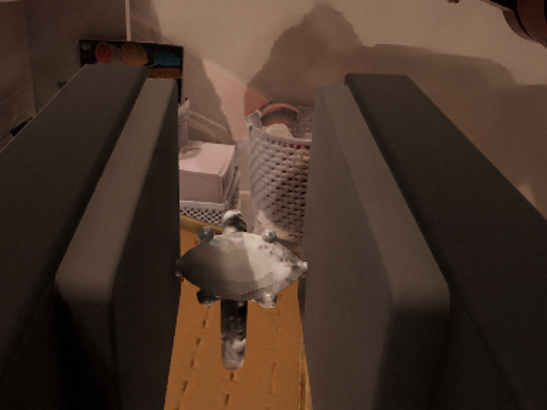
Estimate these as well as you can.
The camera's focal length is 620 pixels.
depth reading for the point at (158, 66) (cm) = 53.9
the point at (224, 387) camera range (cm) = 28.6
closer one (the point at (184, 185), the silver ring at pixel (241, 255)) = silver ring at pixel (241, 255)
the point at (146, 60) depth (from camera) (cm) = 54.1
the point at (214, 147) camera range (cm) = 55.9
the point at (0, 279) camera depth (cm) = 2.9
